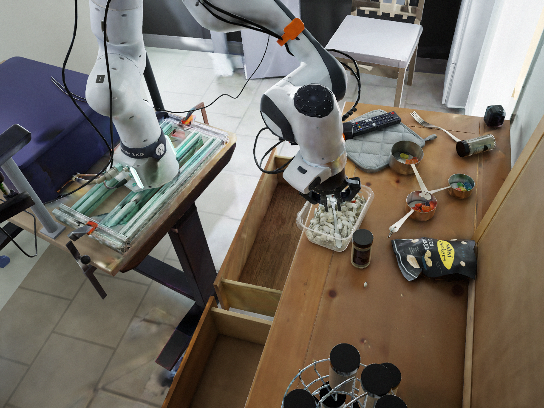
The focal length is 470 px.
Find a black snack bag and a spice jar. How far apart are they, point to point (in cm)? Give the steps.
Black snack bag: pixel (446, 256), depth ≈ 99.5 cm
Spice jar: pixel (487, 143), depth ≈ 124.0 cm
Offset across the image ≈ 33.8 cm
Depth offset = 124.0 − 99.5 = 24.5 cm
Straight-line distance = √(offset across the image² + depth offset²) = √(33.8² + 24.5²) = 41.7 cm
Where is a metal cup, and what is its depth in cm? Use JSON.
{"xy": [414, 195], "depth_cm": 116.2}
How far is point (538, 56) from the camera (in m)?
1.29
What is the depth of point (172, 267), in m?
1.99
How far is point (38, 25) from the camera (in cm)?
203.0
